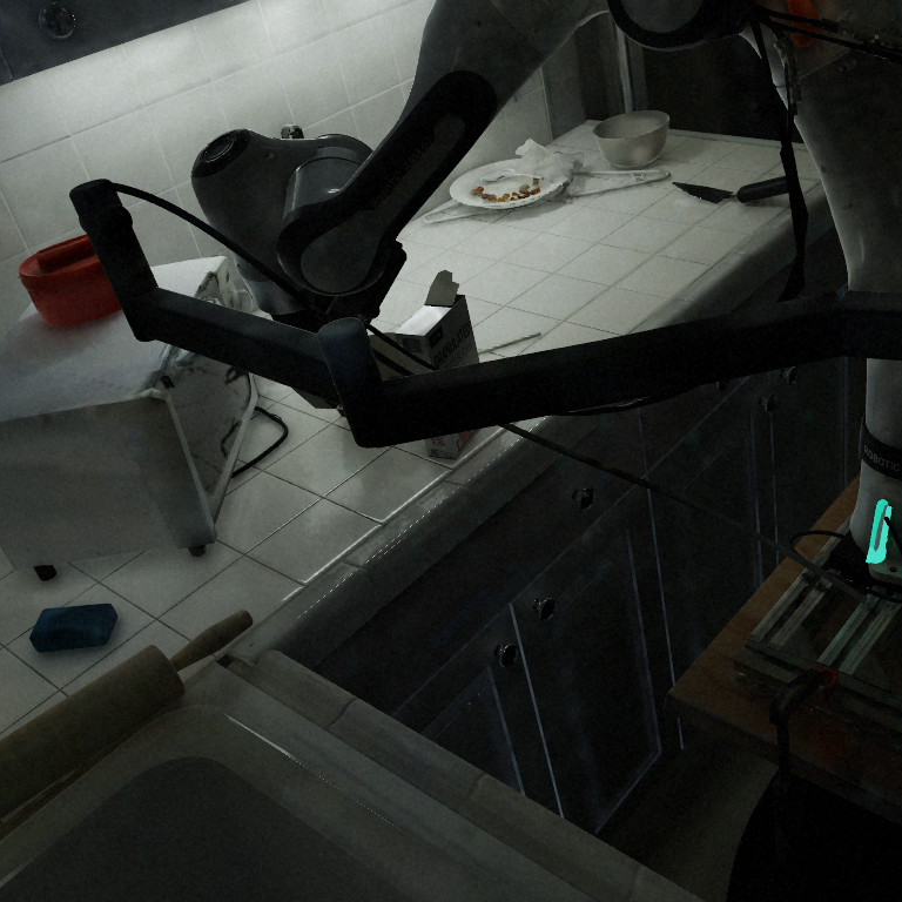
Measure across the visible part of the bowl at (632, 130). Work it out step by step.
True size ≈ 12.7 cm
Edge pixels: (595, 138), (667, 138)
Size in pixels = 667 − 595 = 72 px
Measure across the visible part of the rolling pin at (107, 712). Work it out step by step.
True size ≈ 5.5 cm
Edge pixels: (88, 683), (123, 735)
Size in pixels = √((123 − 88)² + (735 − 683)²) = 63 px
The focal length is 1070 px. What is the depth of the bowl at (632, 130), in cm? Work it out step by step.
Distance from the camera = focal length × true size / size in pixels = 1070 × 12.7 / 72 = 188.7 cm
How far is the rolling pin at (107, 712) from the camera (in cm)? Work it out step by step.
Distance from the camera = focal length × true size / size in pixels = 1070 × 5.5 / 63 = 93.4 cm
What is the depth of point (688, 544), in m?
1.67
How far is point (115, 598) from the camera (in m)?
1.12
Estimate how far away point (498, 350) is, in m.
1.44
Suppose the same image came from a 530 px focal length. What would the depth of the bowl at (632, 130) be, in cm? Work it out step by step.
Distance from the camera = focal length × true size / size in pixels = 530 × 12.7 / 72 = 93.5 cm
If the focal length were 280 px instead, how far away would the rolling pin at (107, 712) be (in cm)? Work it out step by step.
Distance from the camera = focal length × true size / size in pixels = 280 × 5.5 / 63 = 24.4 cm
